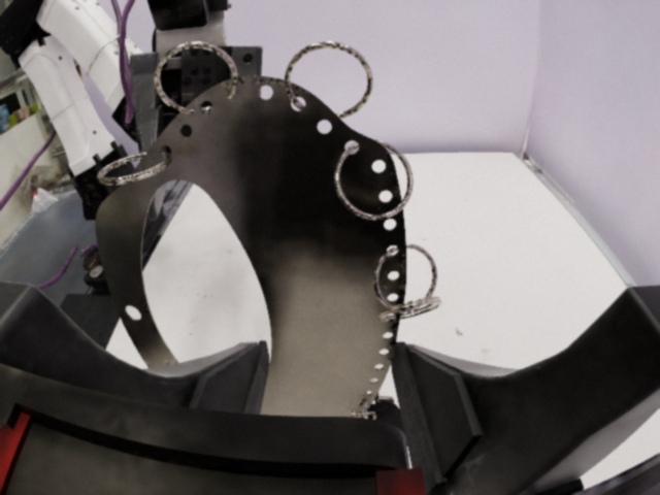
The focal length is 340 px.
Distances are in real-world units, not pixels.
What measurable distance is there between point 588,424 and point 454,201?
21.23 inches

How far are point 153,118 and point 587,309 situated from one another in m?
0.491

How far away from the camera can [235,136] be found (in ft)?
0.297

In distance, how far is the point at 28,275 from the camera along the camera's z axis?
46.4 centimetres

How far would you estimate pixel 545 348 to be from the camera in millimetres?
306

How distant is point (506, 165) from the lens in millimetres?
630

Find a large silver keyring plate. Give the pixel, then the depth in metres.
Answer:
(286, 183), 0.098 metres

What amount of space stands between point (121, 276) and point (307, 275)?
75mm

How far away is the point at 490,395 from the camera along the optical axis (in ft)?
0.204

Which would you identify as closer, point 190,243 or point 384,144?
point 384,144

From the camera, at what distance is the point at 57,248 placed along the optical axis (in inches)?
20.67

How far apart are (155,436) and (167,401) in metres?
0.050

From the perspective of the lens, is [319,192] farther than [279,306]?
No

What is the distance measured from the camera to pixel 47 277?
1.496ft

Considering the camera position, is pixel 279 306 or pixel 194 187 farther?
pixel 194 187

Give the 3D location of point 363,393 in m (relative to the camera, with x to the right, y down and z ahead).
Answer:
(0.016, 0.068, 0.147)

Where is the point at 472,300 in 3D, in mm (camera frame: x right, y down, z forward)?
(168, 62, 371)

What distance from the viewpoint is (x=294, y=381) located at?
5.59 inches
